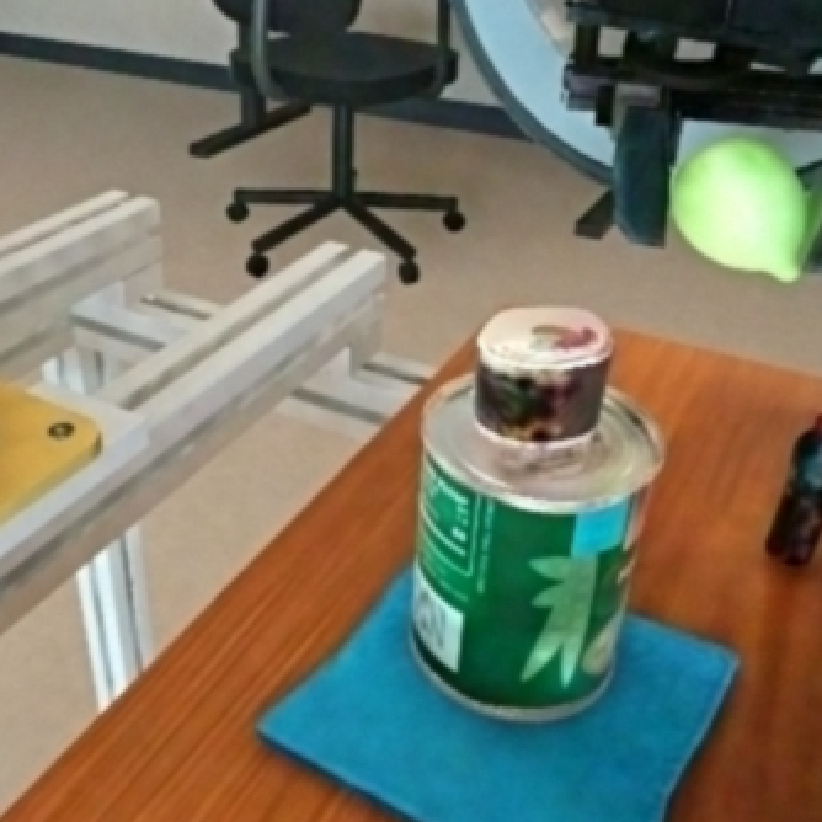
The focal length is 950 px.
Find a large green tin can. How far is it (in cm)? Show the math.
Pixel: (542, 577)
Edge pixels: (418, 538), (634, 561)
Size in the image = √((634 − 418)² + (561 − 538)²) = 217 px
Physical size ≈ 6.1 cm
Distance = focal length × physical size / size in the image = 950 × 6.1 / 217 = 26.7 cm
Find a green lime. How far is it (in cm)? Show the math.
Pixel: (732, 210)
Edge pixels: (731, 265), (747, 138)
Size in the image = √((747 − 731)² + (265 − 138)²) = 128 px
Physical size ≈ 3.5 cm
Distance = focal length × physical size / size in the image = 950 × 3.5 / 128 = 26.0 cm
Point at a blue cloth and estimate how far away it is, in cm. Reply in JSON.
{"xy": [609, 786], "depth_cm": 26.3}
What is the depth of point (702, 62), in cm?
21.9
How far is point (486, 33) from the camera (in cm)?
43.9
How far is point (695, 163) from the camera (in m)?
0.258
